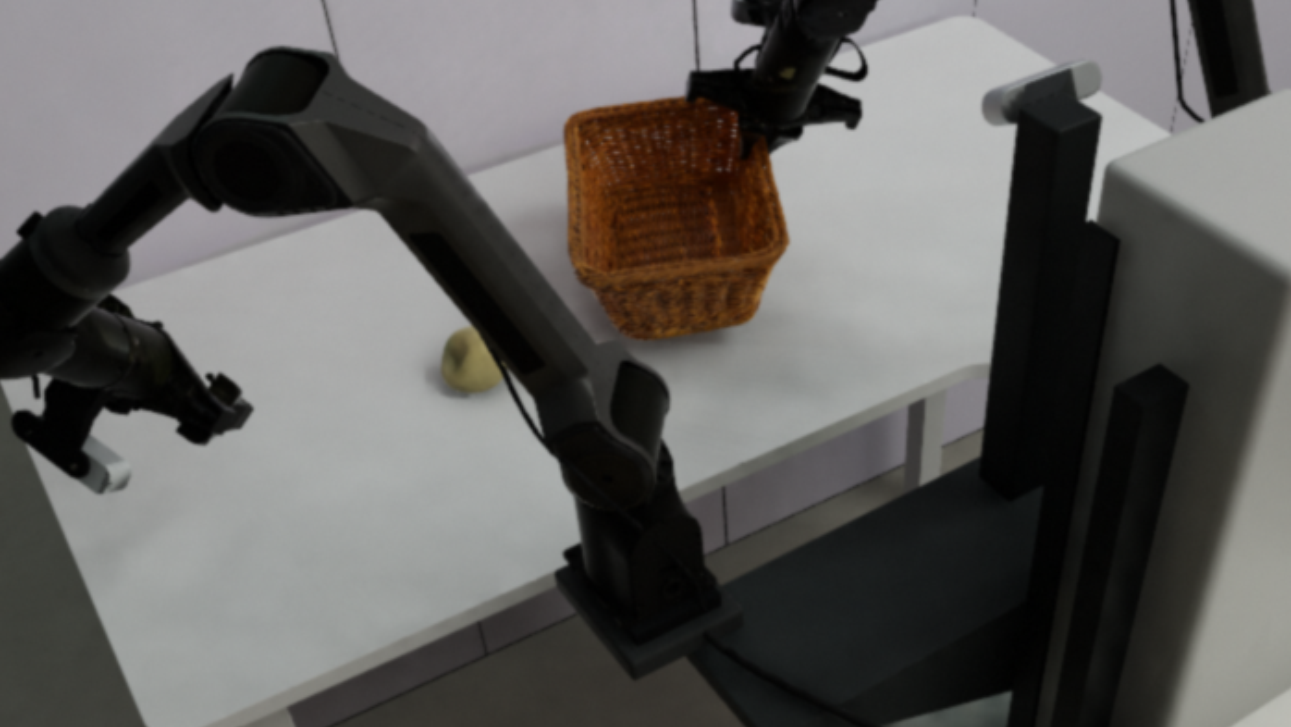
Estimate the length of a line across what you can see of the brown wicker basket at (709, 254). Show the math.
Actual size ≈ 19.3 cm
Edges: (567, 231), (780, 202)
Size in the image = √((780 - 567)² + (231 - 202)²) = 215 px
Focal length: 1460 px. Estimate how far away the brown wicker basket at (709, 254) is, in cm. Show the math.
Depth = focal length × actual size / size in the image = 1460 × 19.3 / 215 = 131.1 cm
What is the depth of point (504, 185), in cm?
157.0
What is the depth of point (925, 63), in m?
1.739
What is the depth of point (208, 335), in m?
1.394
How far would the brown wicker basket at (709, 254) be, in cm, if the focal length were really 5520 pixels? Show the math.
Depth = focal length × actual size / size in the image = 5520 × 19.3 / 215 = 495.5 cm
